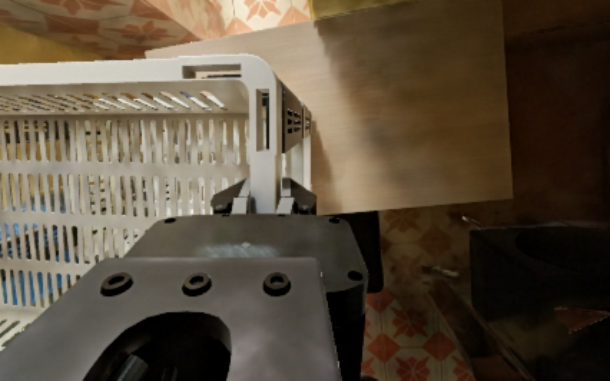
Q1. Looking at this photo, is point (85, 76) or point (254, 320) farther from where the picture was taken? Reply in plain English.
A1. It would be point (85, 76).

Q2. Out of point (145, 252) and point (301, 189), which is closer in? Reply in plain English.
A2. Point (145, 252) is closest.

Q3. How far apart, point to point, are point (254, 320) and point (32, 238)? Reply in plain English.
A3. Best guess: 39.2 cm.

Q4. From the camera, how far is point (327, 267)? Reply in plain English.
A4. About 8.7 cm from the camera.

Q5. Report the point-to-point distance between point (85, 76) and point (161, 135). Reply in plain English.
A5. 8.9 cm

